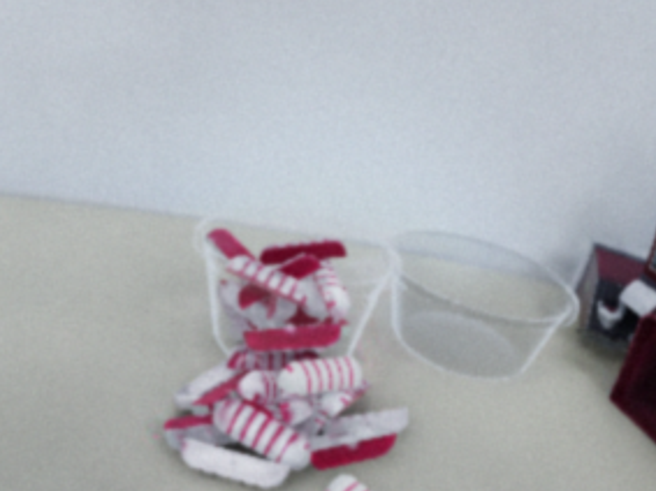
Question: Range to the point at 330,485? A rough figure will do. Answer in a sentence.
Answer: From the lens, the point at 330,485 is about 29 cm away.

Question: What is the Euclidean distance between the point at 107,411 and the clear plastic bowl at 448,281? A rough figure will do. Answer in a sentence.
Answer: From the point at 107,411 to the clear plastic bowl at 448,281 it is 30 cm.

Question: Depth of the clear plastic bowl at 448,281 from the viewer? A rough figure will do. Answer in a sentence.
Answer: The clear plastic bowl at 448,281 has a depth from the camera of 52 cm.

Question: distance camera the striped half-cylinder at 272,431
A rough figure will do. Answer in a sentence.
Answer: The estimated depth of the striped half-cylinder at 272,431 from the camera is 30 cm.

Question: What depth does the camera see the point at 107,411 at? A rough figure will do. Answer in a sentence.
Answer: The point at 107,411 is at a depth of 32 cm.

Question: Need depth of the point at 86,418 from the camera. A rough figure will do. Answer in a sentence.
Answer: Looking through the camera, the point at 86,418 is about 31 cm away.

